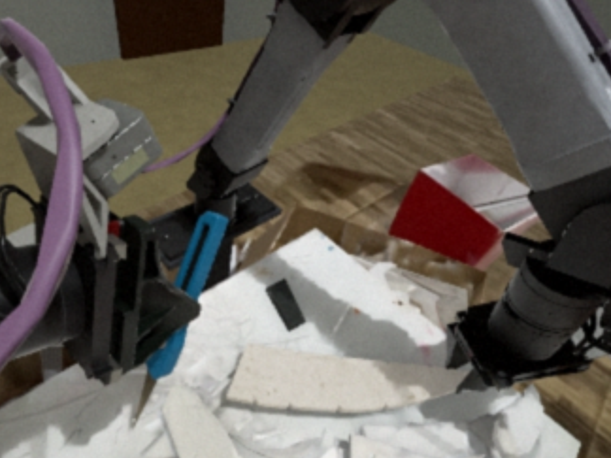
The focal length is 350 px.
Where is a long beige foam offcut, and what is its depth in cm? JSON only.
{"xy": [308, 376], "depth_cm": 38.5}
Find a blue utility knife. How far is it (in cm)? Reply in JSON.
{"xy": [191, 268], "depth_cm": 28.6}
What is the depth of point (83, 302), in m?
0.19
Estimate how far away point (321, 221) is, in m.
1.05
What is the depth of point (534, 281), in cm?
26.4
